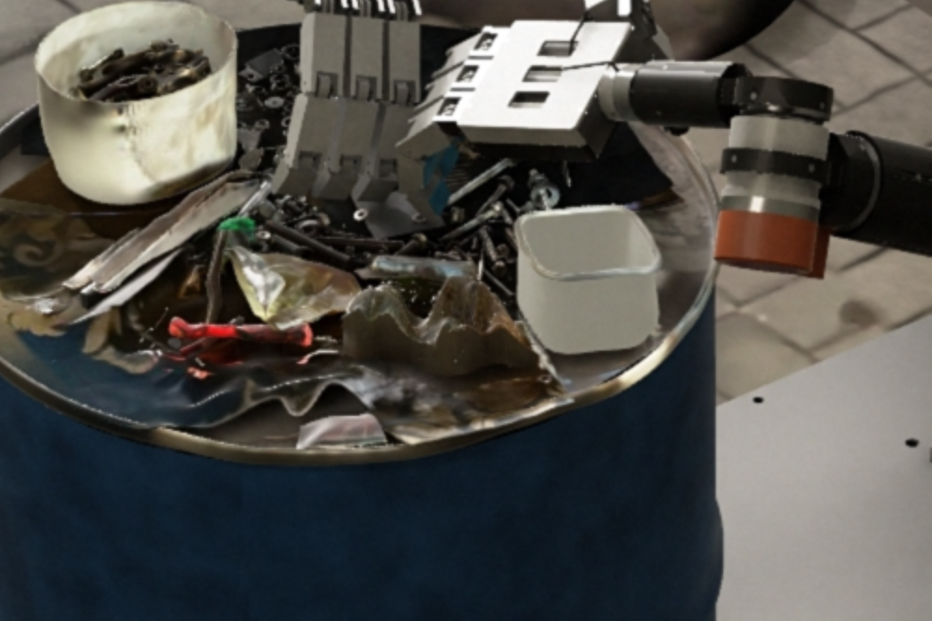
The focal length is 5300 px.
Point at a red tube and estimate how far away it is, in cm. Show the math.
Position in the image: (250, 334)
Endpoints: (169, 327), (312, 334)
Size in the image = √((312 - 169)² + (334 - 327)²) = 143 px
Actual size ≈ 10.4 cm
Distance from the camera = focal length · actual size / size in the image = 5300 · 10.4 / 143 = 385.5 cm
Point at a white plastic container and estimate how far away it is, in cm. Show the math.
Position in the image: (586, 265)
Endpoints: (518, 283), (655, 275)
Size in the image = √((655 - 518)² + (283 - 275)²) = 137 px
Actual size ≈ 10.5 cm
Distance from the camera = focal length · actual size / size in the image = 5300 · 10.5 / 137 = 406.2 cm
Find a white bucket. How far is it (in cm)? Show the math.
Position in the image: (172, 125)
Endpoints: (39, 102), (234, 102)
Size in the image = 234 - 39 = 195 px
Actual size ≈ 15.0 cm
Distance from the camera = focal length · actual size / size in the image = 5300 · 15.0 / 195 = 407.7 cm
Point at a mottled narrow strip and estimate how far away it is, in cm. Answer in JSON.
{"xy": [213, 297], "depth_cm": 392.0}
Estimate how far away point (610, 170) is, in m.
4.056
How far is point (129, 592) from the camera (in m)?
3.884
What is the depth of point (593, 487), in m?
3.859
